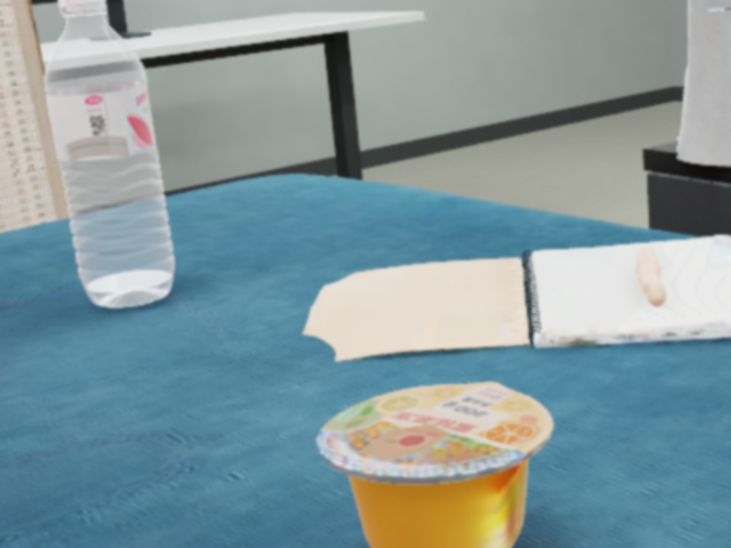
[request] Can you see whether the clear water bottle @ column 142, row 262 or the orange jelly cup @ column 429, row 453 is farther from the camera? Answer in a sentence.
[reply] The clear water bottle lies farther out.
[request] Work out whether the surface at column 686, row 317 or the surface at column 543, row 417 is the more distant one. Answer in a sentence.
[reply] The surface at column 686, row 317, it's more distant.
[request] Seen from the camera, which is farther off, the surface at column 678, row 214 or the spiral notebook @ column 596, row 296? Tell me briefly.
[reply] the surface at column 678, row 214
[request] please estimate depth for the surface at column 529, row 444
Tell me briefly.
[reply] Roughly 47.0 cm from the viewpoint.
